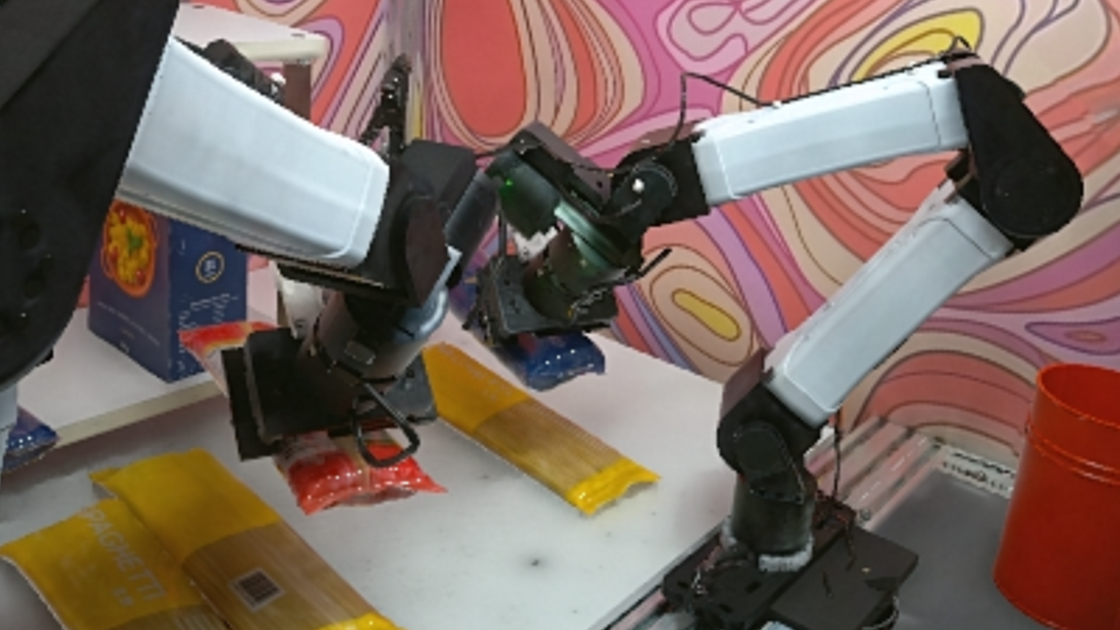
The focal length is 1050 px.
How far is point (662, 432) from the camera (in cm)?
100.5
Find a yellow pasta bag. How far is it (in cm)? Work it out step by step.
Pixel: (298, 592)
Edges: (203, 596), (285, 523)
Span in pixels = sqrt((285 - 203)**2 + (596 - 523)**2) = 110 px
Actual span ~ 7.9 cm
Depth = focal length * actual span / span in pixels = 1050 * 7.9 / 110 = 75.4 cm
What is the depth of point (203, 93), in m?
0.35
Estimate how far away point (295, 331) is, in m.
0.62
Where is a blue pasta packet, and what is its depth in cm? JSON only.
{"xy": [536, 362], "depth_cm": 82.9}
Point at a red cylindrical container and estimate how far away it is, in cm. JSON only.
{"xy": [1073, 457], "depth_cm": 76.2}
